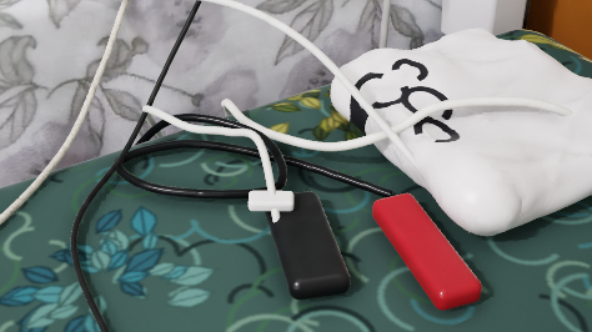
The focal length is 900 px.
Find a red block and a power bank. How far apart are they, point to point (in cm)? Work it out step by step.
Red block: pixel (445, 271), depth ≈ 39.6 cm
Power bank: pixel (301, 246), depth ≈ 41.3 cm
Difference across the image ≈ 6.2 cm
Depth difference = 41.3 - 39.6 = 1.7 cm
Total distance = sqrt(difference across the image^2 + depth difference^2) = sqrt(6.2^2 + 1.7^2) = 6.4 cm
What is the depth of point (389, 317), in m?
0.390
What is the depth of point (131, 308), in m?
0.401
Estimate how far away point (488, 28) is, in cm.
59.8
